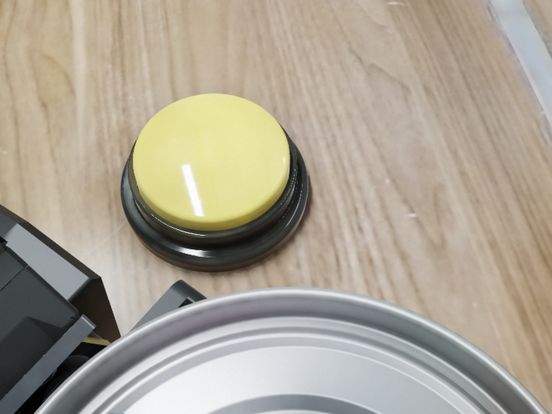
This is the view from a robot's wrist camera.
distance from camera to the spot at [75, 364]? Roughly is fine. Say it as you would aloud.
fourteen centimetres
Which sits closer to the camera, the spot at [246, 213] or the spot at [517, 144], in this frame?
the spot at [246, 213]
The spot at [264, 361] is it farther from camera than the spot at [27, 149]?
no
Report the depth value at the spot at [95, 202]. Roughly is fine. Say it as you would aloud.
thirty-six centimetres
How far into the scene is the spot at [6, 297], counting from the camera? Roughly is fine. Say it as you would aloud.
thirteen centimetres
